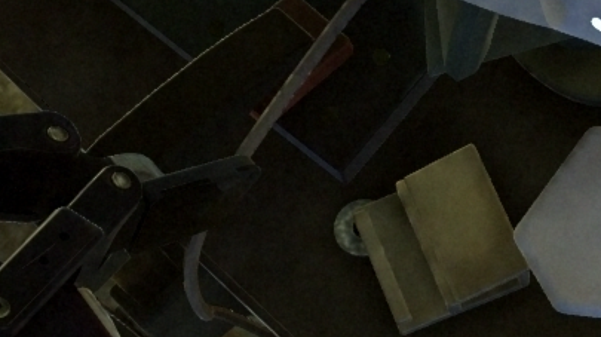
Q: Estimate the small beige stepped block's real width, not how big it looks in the image.
A: 0.044 m
Q: Tell me the distance between the camera and the small beige stepped block.
A: 0.382 m
Q: What's the camera depth reading for the cord at pixel (x=339, y=21)?
A: 0.385 m
